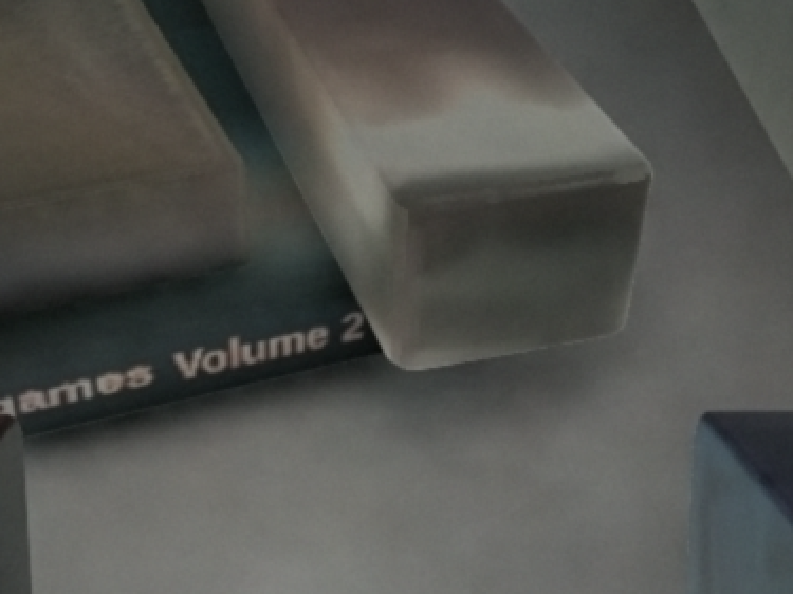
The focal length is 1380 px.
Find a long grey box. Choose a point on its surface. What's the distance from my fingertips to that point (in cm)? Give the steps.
Where the fingertips would meet: pixel (361, 533), depth: about 10.1 cm
Long grey box: pixel (434, 248), depth: about 16.5 cm
Ahead = object depth - fingertip depth = 16.5 - 10.1 = 6.4 cm
Right of the fingertips: about 0.9 cm
Down from the fingertips: about -2.7 cm
Total distance = sqrt(ahead^2 + right^2 + down^2) = sqrt(6.4^2 + 0.9^2 + (-2.7)^2) = 7.0 cm
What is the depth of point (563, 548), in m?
0.175
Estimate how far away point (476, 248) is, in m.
0.167
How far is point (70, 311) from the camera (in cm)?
18.8
